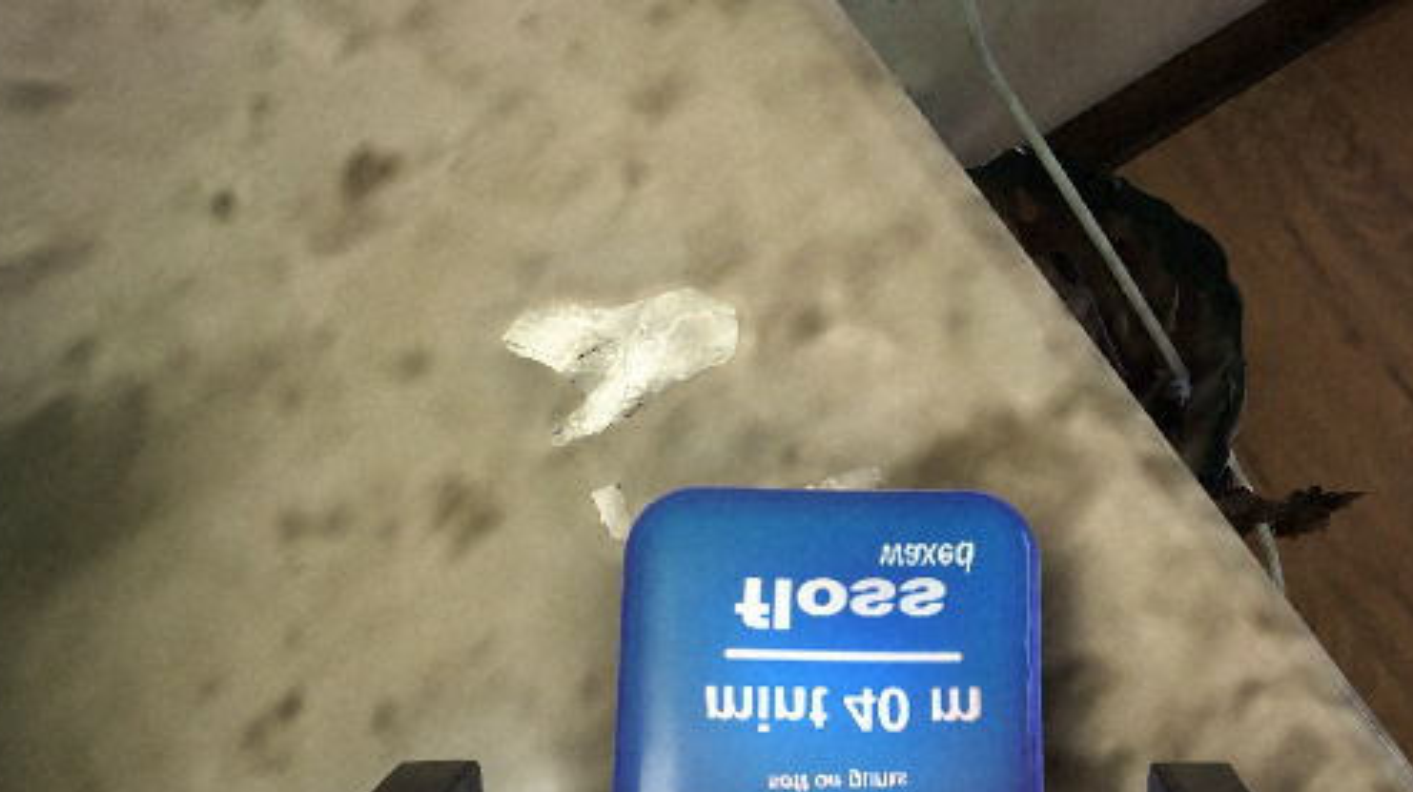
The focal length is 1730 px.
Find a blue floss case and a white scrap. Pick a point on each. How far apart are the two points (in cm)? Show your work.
Blue floss case: pixel (868, 730), depth ≈ 15.8 cm
White scrap: pixel (662, 358), depth ≈ 18.5 cm
Difference in the image plane ≈ 4.2 cm
Depth difference = 18.5 - 15.8 = 2.7 cm
Distance = sqrt(difference in the image plane^2 + depth difference^2) = sqrt(4.2^2 + 2.7^2) = 5.0 cm
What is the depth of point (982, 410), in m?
0.186
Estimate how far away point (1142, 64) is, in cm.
104.6
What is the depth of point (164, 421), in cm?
18.5
